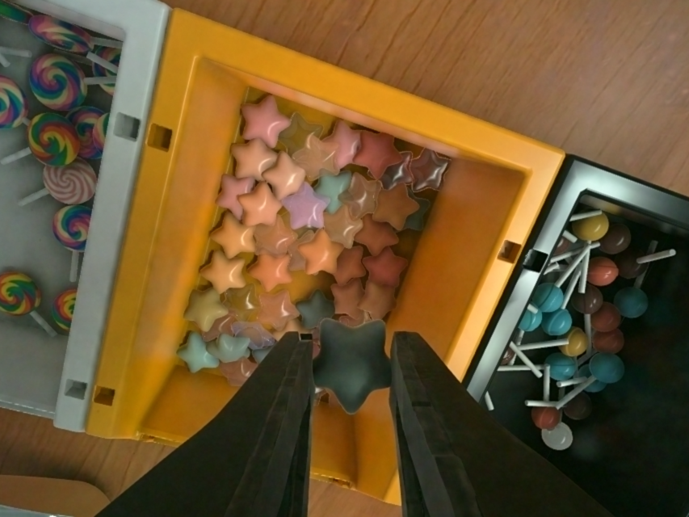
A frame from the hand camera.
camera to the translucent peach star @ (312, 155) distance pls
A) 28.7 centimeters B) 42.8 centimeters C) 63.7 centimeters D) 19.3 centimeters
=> D
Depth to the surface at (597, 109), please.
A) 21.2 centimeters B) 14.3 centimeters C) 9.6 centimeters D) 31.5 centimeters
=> A
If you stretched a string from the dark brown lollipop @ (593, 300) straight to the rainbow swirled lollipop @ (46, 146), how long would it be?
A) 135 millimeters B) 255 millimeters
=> B
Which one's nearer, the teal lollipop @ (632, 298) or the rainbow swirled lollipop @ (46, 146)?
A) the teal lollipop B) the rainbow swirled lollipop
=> B
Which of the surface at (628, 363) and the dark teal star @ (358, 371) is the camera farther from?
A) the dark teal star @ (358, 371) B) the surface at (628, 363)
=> B
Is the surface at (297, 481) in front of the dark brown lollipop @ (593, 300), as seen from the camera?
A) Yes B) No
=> A
